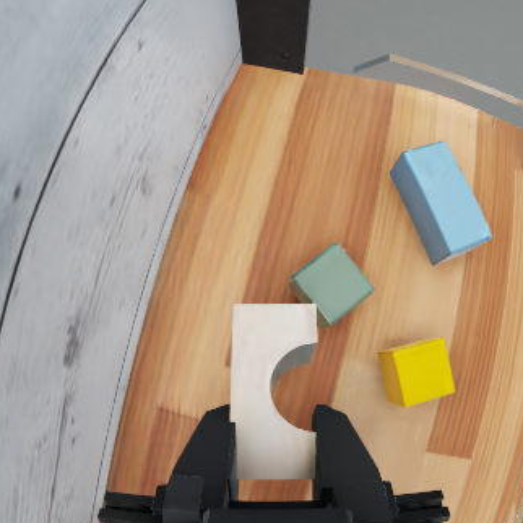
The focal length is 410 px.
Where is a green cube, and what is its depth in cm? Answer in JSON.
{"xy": [346, 285], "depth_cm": 18.9}
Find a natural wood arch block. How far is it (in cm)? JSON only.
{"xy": [276, 452], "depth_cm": 12.3}
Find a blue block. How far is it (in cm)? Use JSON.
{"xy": [457, 215], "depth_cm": 19.3}
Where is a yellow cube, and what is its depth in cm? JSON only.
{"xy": [405, 374], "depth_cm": 18.2}
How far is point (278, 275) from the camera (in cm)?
22.0
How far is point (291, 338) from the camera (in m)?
0.139
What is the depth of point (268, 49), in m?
0.221
